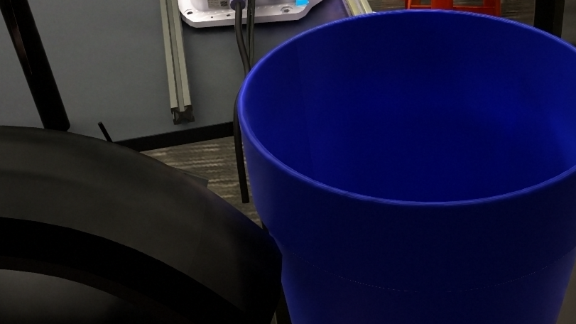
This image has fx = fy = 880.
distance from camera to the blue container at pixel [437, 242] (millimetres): 182
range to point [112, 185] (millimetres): 184
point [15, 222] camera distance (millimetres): 175
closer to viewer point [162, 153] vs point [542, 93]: point [542, 93]
